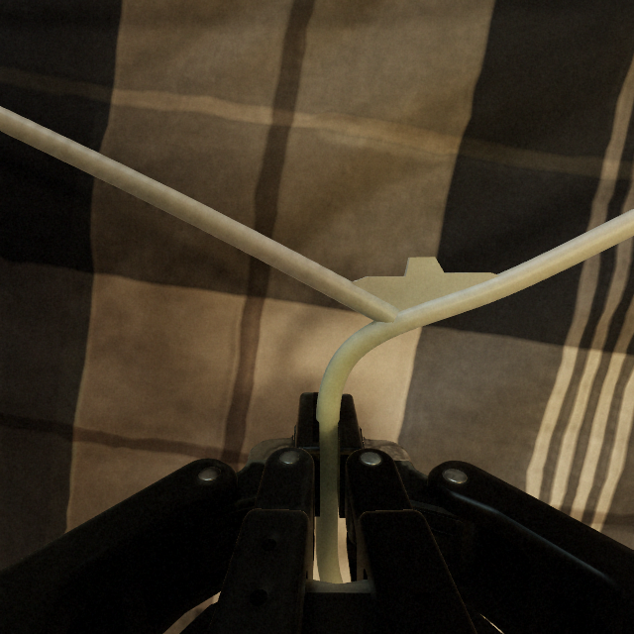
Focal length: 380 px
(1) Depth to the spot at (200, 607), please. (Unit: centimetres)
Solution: 18.0
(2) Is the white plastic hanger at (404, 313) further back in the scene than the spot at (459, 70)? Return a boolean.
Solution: false
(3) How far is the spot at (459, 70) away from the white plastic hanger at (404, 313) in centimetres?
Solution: 11.3
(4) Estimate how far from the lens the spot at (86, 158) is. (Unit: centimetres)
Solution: 11.0
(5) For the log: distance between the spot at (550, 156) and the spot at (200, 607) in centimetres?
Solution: 25.9
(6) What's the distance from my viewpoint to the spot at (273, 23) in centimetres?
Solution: 15.9
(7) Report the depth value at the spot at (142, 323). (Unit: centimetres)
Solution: 17.0
